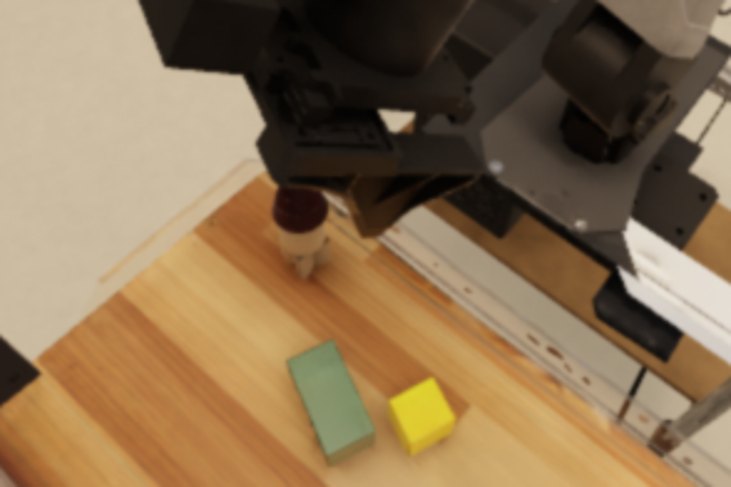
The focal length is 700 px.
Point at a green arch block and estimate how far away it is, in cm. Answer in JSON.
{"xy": [339, 433], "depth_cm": 39.1}
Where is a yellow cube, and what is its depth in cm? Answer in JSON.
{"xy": [418, 403], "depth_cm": 40.5}
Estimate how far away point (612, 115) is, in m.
0.436
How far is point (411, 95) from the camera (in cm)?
27.1
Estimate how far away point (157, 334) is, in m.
0.445
